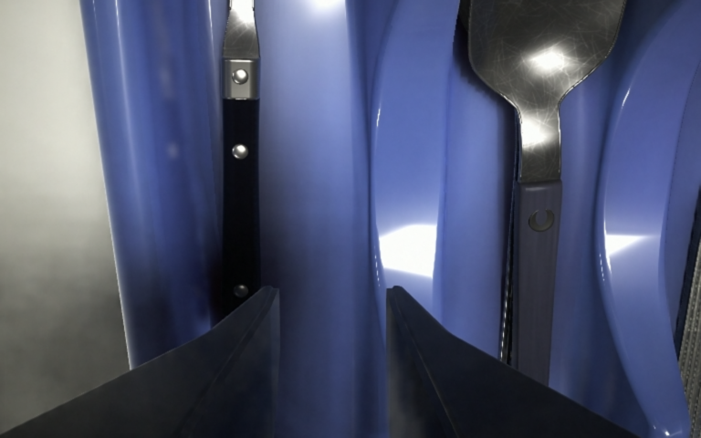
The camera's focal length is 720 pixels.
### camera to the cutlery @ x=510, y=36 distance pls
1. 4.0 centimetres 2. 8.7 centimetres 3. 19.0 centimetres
3.

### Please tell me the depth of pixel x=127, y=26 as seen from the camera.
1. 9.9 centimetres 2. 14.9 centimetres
2.

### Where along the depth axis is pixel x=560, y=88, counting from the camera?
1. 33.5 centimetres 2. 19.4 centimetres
2.

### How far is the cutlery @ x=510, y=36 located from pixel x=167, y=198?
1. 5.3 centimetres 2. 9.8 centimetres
2.

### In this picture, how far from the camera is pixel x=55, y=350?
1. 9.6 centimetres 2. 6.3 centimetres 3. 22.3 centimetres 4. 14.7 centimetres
3.

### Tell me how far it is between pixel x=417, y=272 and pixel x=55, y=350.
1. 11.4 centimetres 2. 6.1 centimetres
1.

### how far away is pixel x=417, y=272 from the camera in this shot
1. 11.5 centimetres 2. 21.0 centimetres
2.

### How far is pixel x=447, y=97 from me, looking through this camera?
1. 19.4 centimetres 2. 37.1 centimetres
1.

